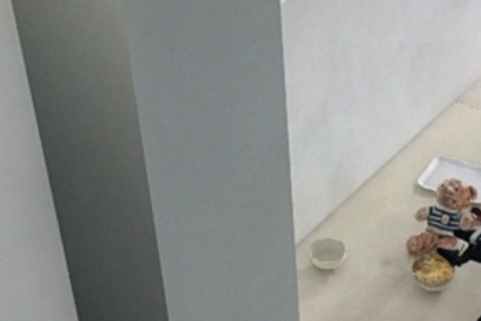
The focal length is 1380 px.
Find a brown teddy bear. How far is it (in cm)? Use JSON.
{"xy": [441, 217], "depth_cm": 448.2}
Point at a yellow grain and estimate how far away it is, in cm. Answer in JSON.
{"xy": [438, 269], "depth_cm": 437.4}
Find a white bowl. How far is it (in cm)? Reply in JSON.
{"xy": [318, 252], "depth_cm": 447.4}
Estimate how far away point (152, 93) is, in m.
3.01
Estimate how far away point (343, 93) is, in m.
4.46
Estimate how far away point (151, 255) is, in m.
3.29
